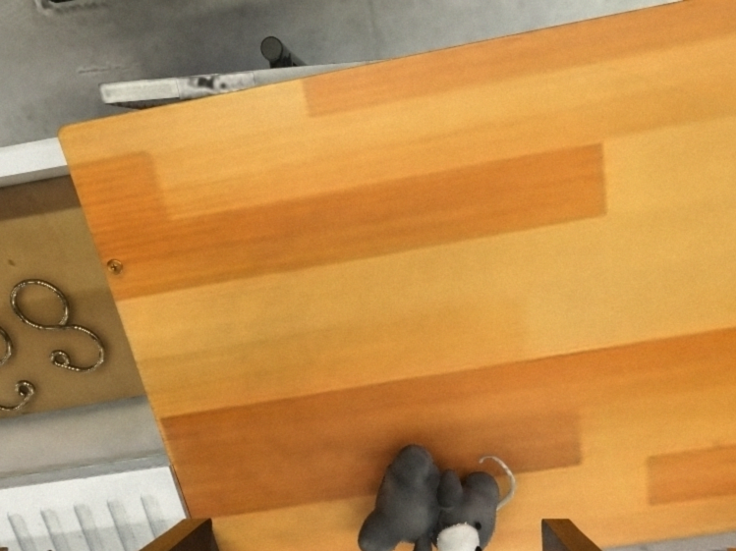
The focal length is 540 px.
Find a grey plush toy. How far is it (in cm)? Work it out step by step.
Position in the image: (435, 507)
Endpoints: (381, 482), (492, 535)
Span in the image = sqrt((492 - 381)^2 + (535 - 482)^2) = 123 px
Physical span ≈ 5.7 cm
Depth = focal length * physical span / span in the image = 540 * 5.7 / 123 = 25.0 cm
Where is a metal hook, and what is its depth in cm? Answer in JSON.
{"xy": [2, 361], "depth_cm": 35.8}
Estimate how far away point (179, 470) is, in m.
0.272
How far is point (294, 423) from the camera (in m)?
0.264
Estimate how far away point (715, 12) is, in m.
0.209
